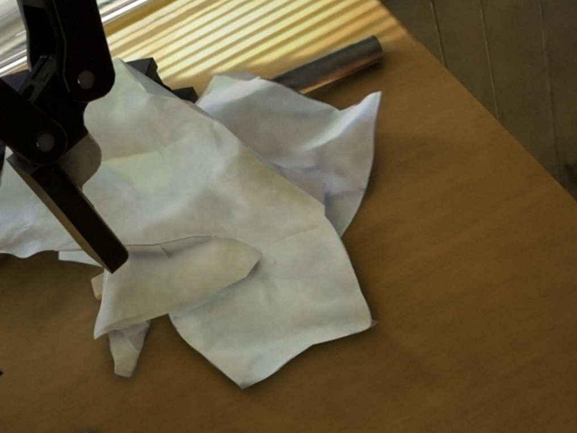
depth reading for pixel x=193, y=354:
46.5 cm
pixel x=31, y=27 depth value:
20.1 cm
distance from camera to pixel x=214, y=397:
44.1 cm
nearer to lens (pixel x=515, y=36 / pixel x=167, y=36):
Pixel x=167, y=36
measured depth of pixel x=480, y=116:
52.0 cm
